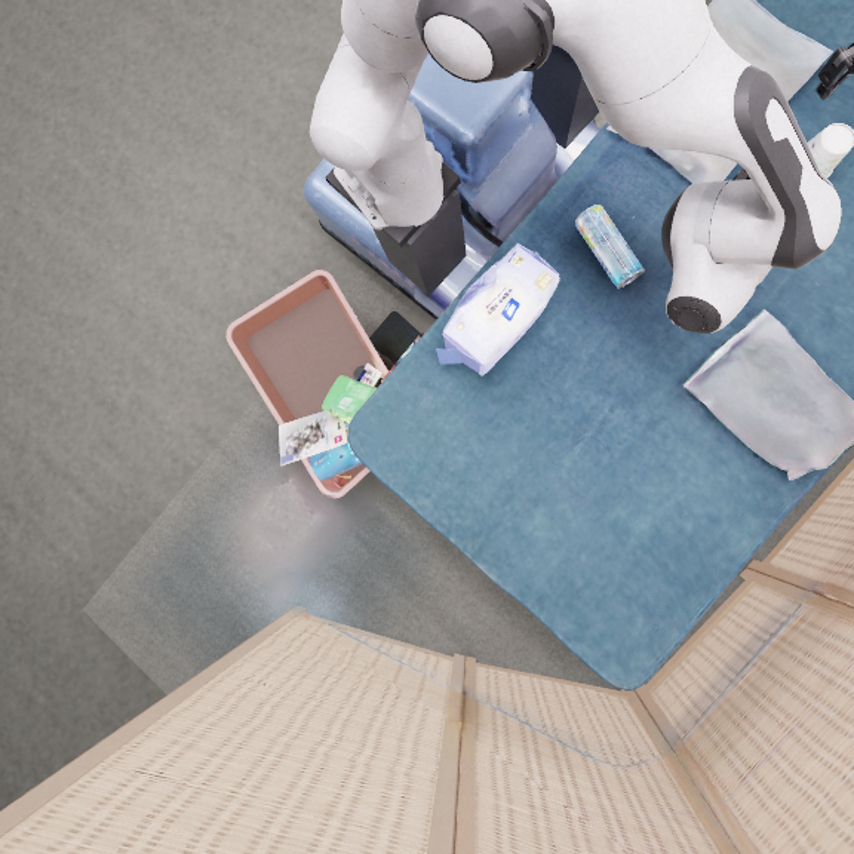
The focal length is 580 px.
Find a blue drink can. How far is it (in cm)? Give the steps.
Position in the image: (608, 251)
Opposite edges: (585, 210), (632, 281)
Apparent size = sqrt((632 - 585)**2 + (281 - 210)**2) = 85 px
Actual size ~ 15.4 cm
Distance from the camera = focal length * actual size / apparent size = 580 * 15.4 / 85 = 105.1 cm
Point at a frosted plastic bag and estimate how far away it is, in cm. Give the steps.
Position in the image: (792, 396)
Opposite edges: (722, 344), (836, 457)
Apparent size = sqrt((836 - 722)**2 + (457 - 344)**2) = 161 px
Actual size ~ 25.8 cm
Distance from the camera = focal length * actual size / apparent size = 580 * 25.8 / 161 = 92.9 cm
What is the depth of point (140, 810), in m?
0.79
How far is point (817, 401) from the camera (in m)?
0.98
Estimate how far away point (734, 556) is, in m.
1.02
